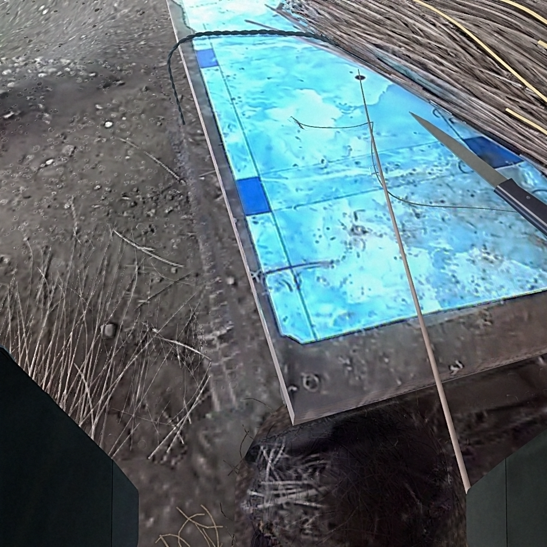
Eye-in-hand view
What up/down adjustment of the end effector, in its own frame, centers it on the knife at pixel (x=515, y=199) in cm?
Answer: up by 12.5 cm
What up/down adjustment of the end effector, in its own frame, centers it on the spot at pixel (x=532, y=149) in cm?
Answer: up by 18.6 cm
What up/down adjustment of the end effector, in its own frame, centers it on the spot at pixel (x=525, y=143) in cm?
Answer: up by 19.2 cm
right shift needed to reach the long thin stick at (x=464, y=473)? Reply YES or NO.
Answer: YES
Tell the distance of the fingers tips to the spot at pixel (x=460, y=465). Report lengths in cm.
Answer: 19.1 cm
Report the depth value at the knife. Report lengths in cm.
Answer: 33.4 cm
